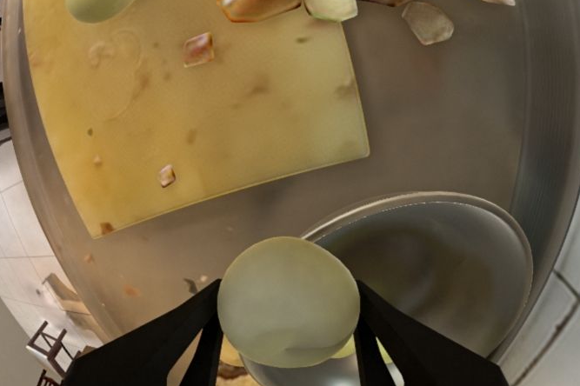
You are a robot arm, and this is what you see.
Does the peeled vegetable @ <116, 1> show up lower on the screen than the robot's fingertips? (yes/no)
no

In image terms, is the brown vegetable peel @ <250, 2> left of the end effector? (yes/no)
yes

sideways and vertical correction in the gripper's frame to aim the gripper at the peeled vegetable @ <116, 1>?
left 4.5 in, up 6.6 in

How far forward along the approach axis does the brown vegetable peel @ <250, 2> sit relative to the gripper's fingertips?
3.6 in

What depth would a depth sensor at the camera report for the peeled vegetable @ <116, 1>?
3.7 in

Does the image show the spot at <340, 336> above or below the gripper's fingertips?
below

